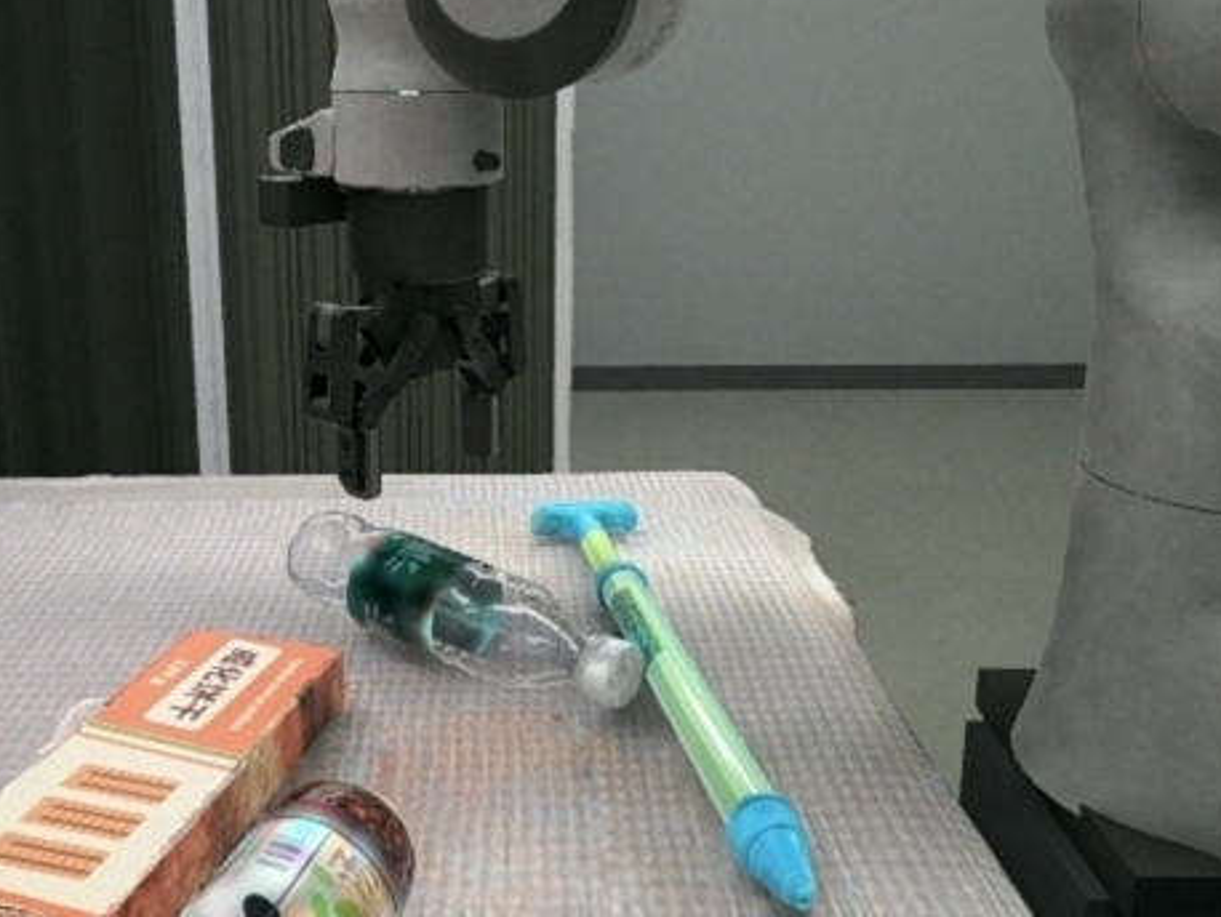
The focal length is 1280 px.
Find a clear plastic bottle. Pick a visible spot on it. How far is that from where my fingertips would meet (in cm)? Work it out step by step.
Where the fingertips would meet: pixel (565, 711), depth ~ 7.2 cm
Clear plastic bottle: pixel (483, 619), depth ~ 65.9 cm
Ahead = object depth - fingertip depth = 65.9 - 7.2 = 58.7 cm
Right of the fingertips ~ -0.8 cm
Down from the fingertips ~ 12.2 cm
Distance = sqrt(ahead**2 + right**2 + down**2) = sqrt(58.7**2 + (-0.8)**2 + 12.2**2) = 60.0 cm
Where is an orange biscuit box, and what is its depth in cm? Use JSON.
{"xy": [78, 811], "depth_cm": 50.8}
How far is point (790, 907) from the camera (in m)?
0.50
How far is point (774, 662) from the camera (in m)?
0.70
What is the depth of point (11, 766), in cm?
60.3
